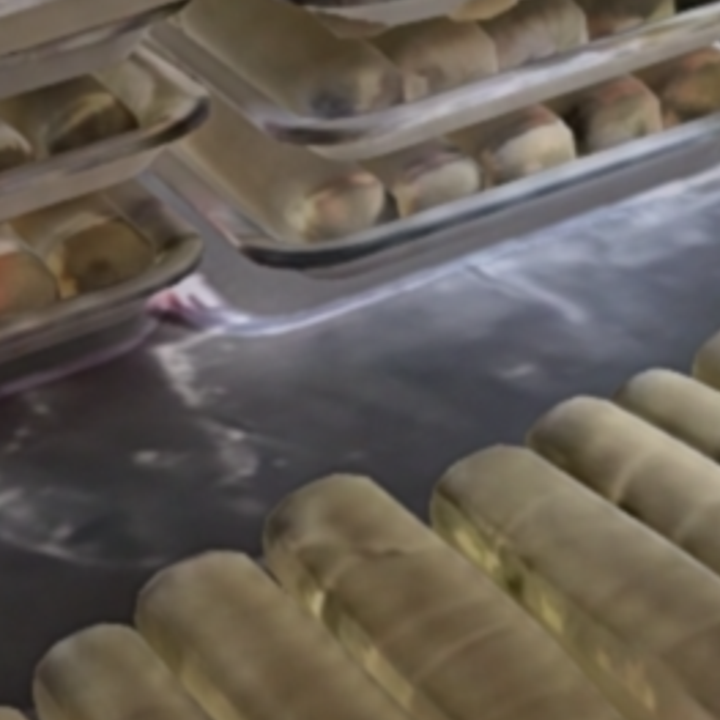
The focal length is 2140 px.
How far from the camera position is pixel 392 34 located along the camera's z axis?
0.481 metres

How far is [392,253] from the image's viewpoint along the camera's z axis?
1.573 ft

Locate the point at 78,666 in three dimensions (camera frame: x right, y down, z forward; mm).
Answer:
(-46, 50, 347)

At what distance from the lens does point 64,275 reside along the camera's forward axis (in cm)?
46.9

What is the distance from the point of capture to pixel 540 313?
469mm

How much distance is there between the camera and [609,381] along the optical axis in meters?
0.440

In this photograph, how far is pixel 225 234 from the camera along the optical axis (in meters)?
0.480

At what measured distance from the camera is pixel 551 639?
33.6 centimetres

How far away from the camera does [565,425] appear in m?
0.388

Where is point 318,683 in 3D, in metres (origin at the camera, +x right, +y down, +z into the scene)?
(-0.006, 0.050, 0.331)

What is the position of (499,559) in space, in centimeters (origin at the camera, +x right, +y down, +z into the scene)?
(2.4, 3.4, 36.1)

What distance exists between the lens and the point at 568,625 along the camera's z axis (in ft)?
1.125
